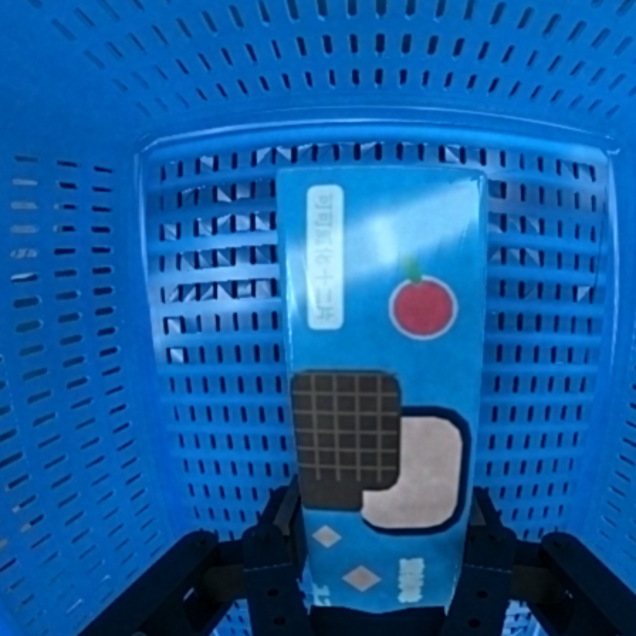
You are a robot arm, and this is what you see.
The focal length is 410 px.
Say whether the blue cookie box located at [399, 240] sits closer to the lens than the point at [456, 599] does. No
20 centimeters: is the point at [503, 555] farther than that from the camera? No
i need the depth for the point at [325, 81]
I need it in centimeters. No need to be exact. 12 centimeters
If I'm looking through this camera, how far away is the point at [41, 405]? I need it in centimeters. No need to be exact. 11 centimeters
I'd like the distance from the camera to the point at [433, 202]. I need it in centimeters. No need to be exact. 9 centimeters
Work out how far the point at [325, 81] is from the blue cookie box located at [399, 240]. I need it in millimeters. 70 millimeters
